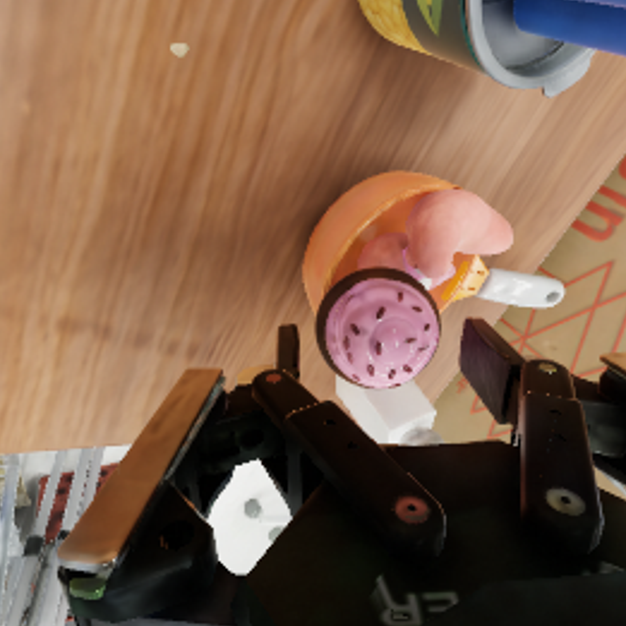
I need the width of the pink toy cupcake. Give it in cm.
5 cm
camera to the pink plush distance pls
Give it in cm.
17 cm
